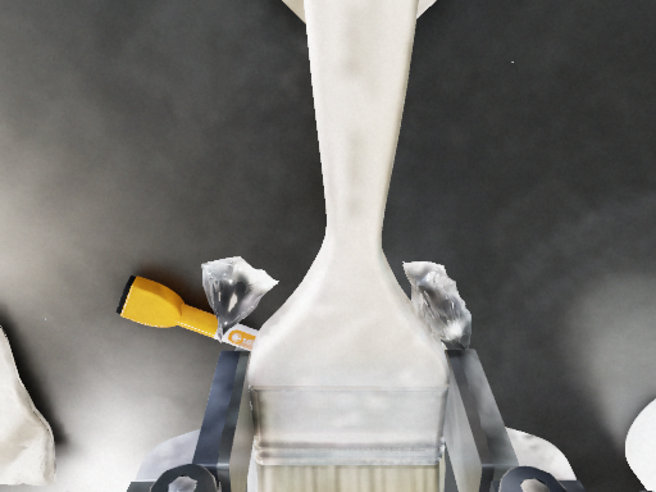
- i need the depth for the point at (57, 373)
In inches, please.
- That's 11.2in.
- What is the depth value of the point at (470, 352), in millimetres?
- About 136mm.
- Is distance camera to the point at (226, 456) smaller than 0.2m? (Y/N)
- Y
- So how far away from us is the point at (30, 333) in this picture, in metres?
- I'd estimate 0.272m.
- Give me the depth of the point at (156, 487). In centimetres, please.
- Looks like 9.9cm.
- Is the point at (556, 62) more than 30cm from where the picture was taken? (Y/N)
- N
